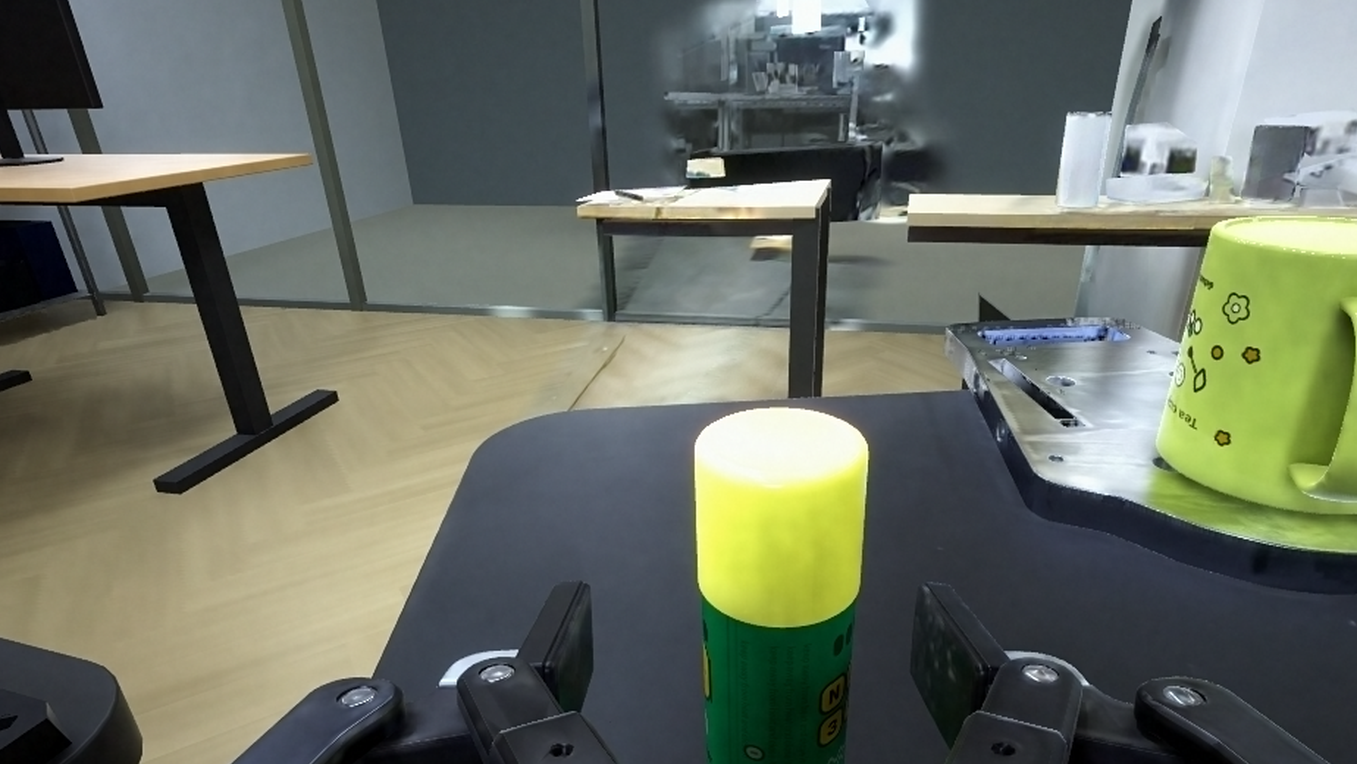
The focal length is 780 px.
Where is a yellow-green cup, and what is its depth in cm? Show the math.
Location: (1257, 413)
Edge pixels: (1279, 508), (1353, 218)
Span in the image = √((1353 − 1279)² + (508 − 218)²) = 299 px
Real span ≈ 12.1 cm
Depth = focal length × real span ÷ span in the image = 780 × 12.1 ÷ 299 = 31.6 cm
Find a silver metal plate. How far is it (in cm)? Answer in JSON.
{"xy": [1081, 466], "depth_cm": 33.0}
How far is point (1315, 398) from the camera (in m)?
0.275
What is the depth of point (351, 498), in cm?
187.6
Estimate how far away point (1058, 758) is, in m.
0.090
